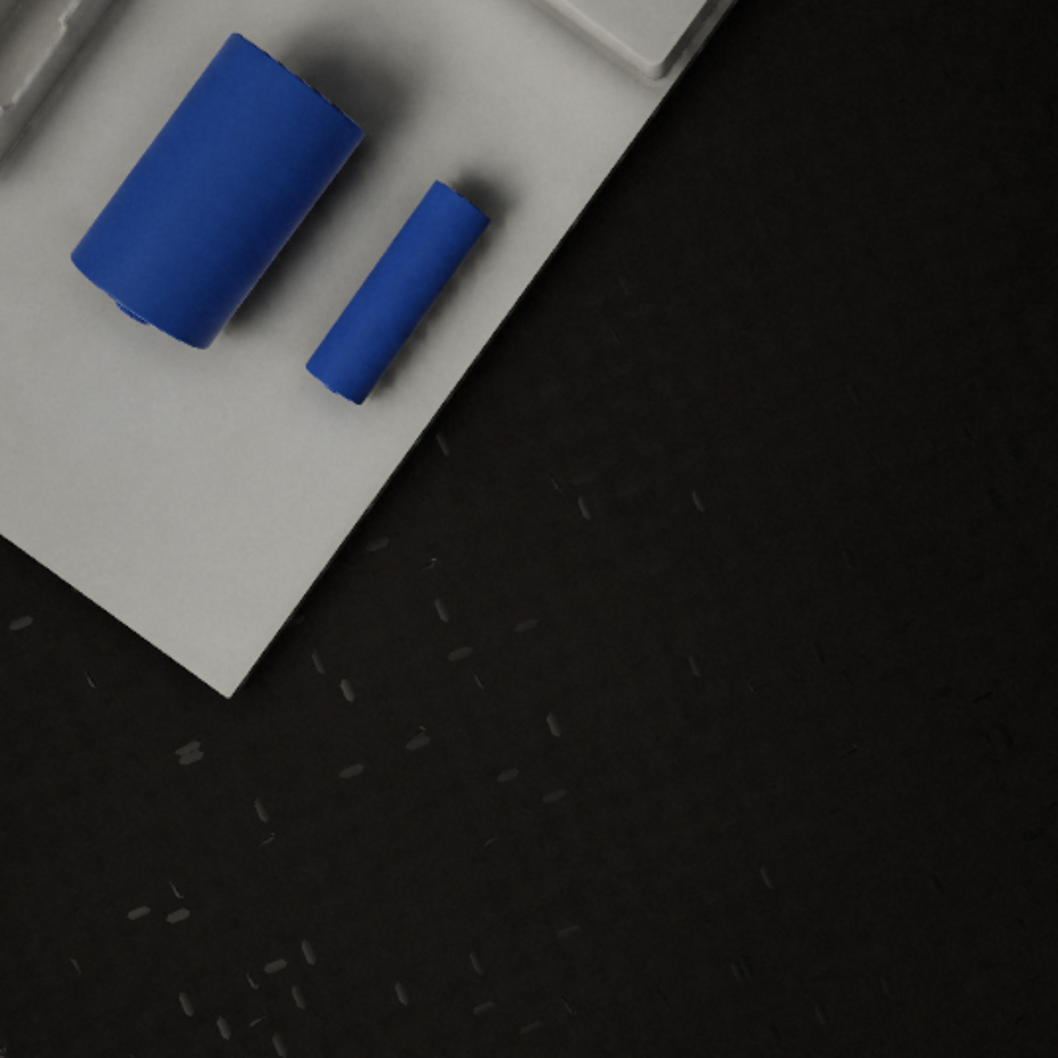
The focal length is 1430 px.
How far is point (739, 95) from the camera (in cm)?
32.2
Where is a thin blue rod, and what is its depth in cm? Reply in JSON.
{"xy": [376, 338], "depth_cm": 30.4}
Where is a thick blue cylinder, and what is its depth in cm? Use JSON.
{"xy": [166, 208], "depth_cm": 28.5}
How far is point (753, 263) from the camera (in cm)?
32.4
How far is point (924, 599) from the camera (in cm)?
32.6
